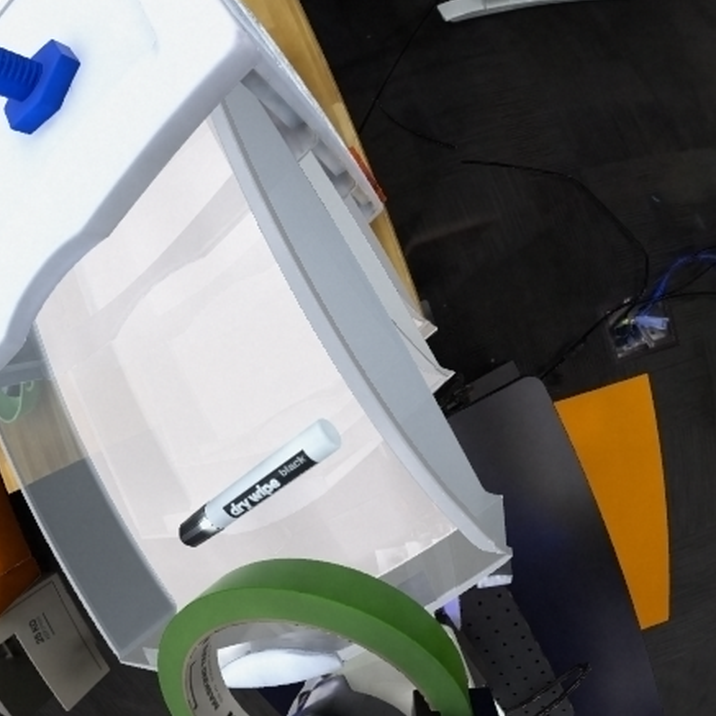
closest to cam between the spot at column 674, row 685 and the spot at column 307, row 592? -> spot at column 307, row 592
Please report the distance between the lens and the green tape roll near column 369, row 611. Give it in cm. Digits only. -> 9.0
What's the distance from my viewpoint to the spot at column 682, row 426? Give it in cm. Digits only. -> 94.3
